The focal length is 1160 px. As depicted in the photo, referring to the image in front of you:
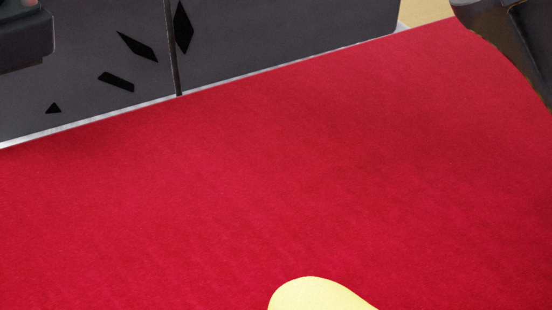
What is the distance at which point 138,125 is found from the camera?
62.7cm

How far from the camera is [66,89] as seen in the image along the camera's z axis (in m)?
0.902

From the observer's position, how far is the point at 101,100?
929 mm

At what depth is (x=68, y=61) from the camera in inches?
35.01

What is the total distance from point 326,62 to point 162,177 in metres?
0.158

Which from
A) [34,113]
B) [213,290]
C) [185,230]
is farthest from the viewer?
[34,113]

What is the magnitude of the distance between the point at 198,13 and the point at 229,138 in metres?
0.337

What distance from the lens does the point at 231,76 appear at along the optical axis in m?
1.002

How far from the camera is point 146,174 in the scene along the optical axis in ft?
1.935

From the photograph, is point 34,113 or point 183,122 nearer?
point 183,122

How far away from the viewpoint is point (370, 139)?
635 millimetres

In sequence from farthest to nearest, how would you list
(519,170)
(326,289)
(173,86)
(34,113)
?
(173,86)
(34,113)
(519,170)
(326,289)

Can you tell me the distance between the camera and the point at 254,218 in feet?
1.863

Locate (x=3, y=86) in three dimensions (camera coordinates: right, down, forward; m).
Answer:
(-0.203, -0.051, 0.866)

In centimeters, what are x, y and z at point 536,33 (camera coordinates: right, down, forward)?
(8.5, -4.0, 38.0)

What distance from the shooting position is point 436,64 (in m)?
0.711

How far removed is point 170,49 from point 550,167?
10.66 inches

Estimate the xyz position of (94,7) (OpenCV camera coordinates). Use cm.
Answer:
(-13.7, -11.1, 87.8)

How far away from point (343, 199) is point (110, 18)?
0.368 meters

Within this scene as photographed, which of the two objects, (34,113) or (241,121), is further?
(34,113)

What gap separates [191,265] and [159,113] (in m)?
0.130

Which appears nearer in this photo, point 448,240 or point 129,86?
point 448,240

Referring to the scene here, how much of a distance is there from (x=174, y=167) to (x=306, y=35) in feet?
1.488
